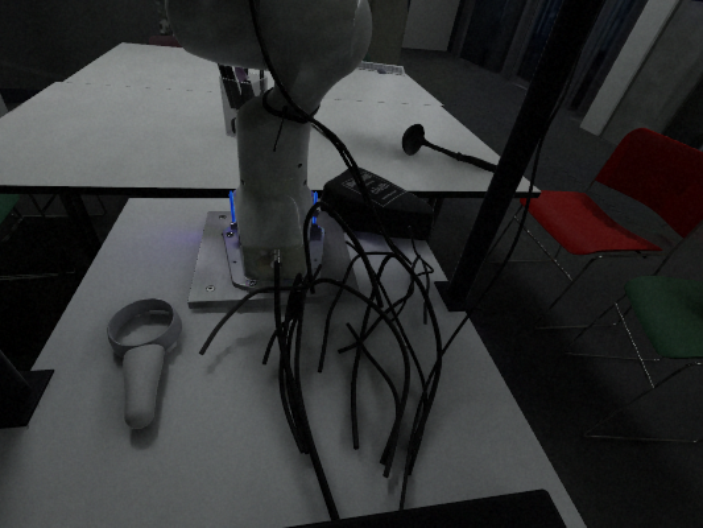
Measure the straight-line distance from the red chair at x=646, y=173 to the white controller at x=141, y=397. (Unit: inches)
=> Straight line: 76.9 in.
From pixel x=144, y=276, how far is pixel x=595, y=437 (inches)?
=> 59.0 in or so.
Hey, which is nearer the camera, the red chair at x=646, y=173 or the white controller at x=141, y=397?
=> I'd say the white controller.
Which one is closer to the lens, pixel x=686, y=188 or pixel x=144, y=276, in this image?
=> Pixel x=144, y=276 sits closer.
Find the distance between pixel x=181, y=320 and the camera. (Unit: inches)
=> Roughly 19.3 in.
